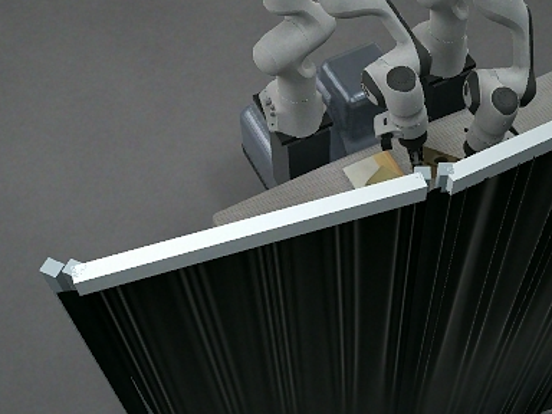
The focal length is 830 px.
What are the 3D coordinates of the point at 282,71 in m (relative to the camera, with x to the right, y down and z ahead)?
(0.017, -0.352, 2.164)

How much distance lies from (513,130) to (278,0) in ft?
2.529

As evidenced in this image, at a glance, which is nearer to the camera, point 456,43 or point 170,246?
point 170,246

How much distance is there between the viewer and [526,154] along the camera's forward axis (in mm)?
1104

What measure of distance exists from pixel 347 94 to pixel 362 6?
62.3 centimetres

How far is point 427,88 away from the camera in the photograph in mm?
2589

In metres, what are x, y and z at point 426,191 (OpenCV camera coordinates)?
(0.195, -0.020, 1.078)

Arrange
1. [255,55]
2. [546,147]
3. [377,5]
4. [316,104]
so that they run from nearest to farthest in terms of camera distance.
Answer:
[546,147]
[377,5]
[255,55]
[316,104]

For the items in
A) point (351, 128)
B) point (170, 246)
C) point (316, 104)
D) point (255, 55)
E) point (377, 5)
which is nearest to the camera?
point (170, 246)

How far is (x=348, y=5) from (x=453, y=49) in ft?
2.245

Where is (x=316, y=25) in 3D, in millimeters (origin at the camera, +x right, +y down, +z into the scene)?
(106, -471, 2158)

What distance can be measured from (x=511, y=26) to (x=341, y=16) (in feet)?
1.376

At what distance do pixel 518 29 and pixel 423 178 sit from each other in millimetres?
1064

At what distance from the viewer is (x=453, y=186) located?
3.542 feet

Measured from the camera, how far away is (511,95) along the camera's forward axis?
6.451 feet

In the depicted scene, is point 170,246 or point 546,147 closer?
point 170,246

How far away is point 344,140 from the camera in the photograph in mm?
2624

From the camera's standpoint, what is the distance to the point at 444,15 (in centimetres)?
233.0

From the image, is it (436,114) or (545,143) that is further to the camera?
(436,114)

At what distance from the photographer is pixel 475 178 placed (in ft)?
3.580

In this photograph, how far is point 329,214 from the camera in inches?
41.58

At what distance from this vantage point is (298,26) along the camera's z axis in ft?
7.067

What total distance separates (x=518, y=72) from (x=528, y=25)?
0.394ft
